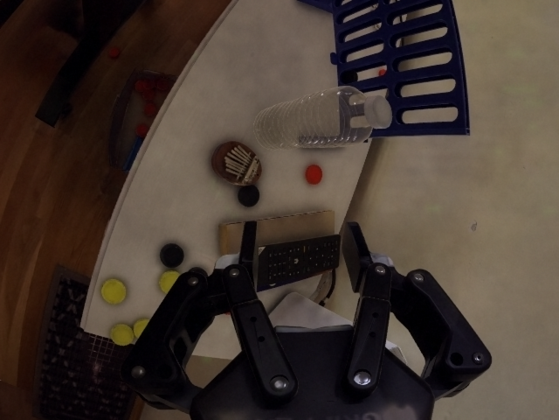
Tell me: the black remote near (307, 262) or the spot at pixel (127, 165), which is nearer the camera? Reply in plain English.
=> The black remote near (307, 262) is nearer.
Tell me: the spot at pixel (317, 271) or the blue rack near (374, 61), which is nearer the camera? Reply in plain English.
=> The blue rack near (374, 61) is nearer.
Tell me: the clear plastic bottle near (297, 116) or the spot at pixel (142, 409), which is nearer the camera? Reply in plain English.
=> The clear plastic bottle near (297, 116) is nearer.
